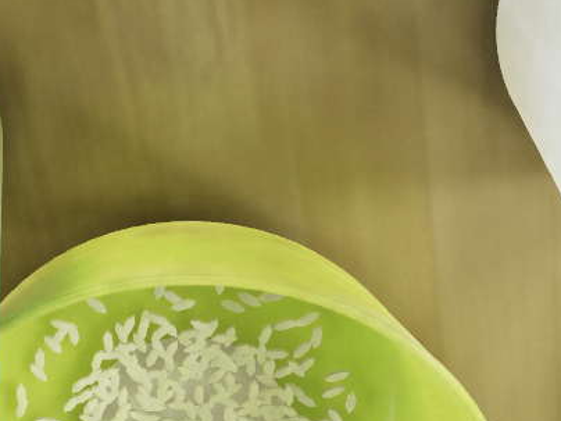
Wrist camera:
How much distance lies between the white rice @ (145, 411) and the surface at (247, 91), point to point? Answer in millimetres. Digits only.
78
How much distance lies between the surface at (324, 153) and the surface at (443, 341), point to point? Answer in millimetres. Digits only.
53
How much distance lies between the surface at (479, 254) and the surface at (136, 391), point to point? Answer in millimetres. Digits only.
79
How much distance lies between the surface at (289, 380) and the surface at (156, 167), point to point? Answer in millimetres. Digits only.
59
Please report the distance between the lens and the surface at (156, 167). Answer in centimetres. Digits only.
24.0
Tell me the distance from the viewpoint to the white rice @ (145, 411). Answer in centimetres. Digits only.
26.3
